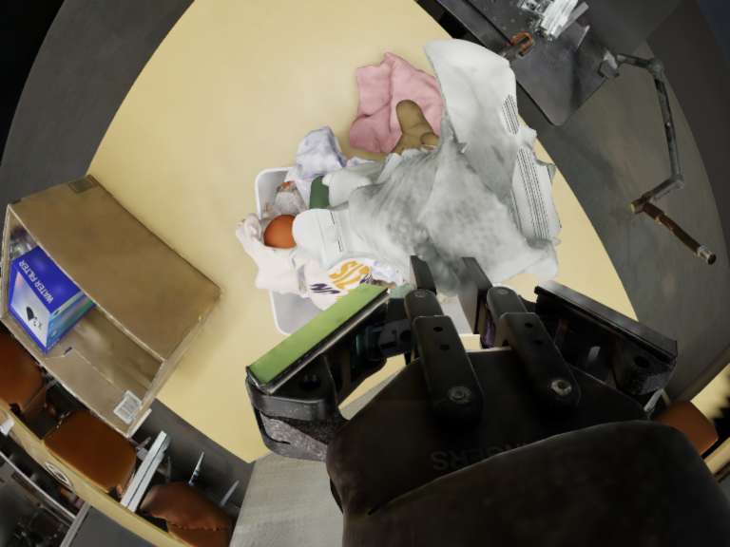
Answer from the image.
[request] Length of the straight line joining the white towel located at [492, 200] and the brown cardboard box located at [86, 238]? No need to be exact.
[reply] 28 inches
[request] Length of the straight line joining point [408, 206] and point [376, 508]? No need to be exact.
[reply] 6 inches
[request] Length of the straight line joining point [320, 134] and point [500, 152]? No need to be exact.
[reply] 14 inches
[request] Length of the straight line joining point [559, 340] and point [103, 322]? No need to be exact.
[reply] 42 inches
[request] Distance of the brown cardboard box located at [86, 238] from the lens? No need to be exact.
[reply] 21 inches
[request] What's the depth to the white towel located at [492, 200]? No need to be exact.
[reply] 6 inches
